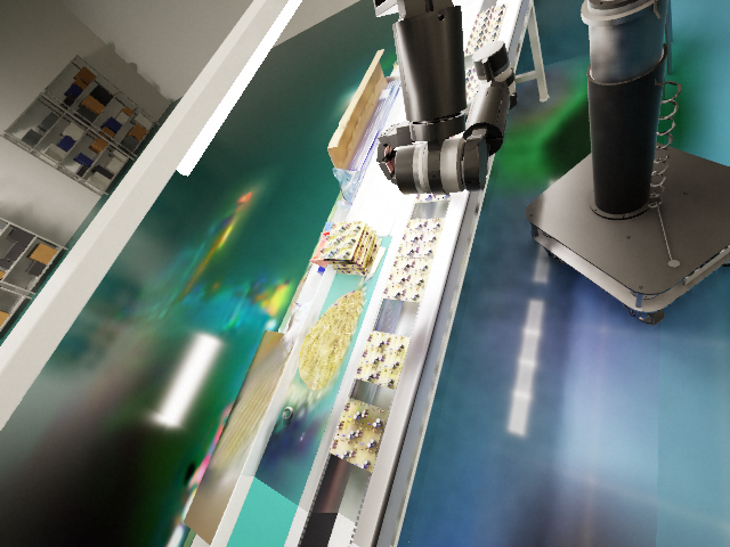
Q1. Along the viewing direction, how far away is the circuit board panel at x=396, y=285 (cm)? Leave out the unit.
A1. 111

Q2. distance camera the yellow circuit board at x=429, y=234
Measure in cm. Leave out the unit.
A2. 115

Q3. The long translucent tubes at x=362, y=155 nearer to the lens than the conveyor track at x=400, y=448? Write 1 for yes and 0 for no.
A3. 0

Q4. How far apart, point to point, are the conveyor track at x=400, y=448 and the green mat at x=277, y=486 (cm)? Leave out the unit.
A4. 40

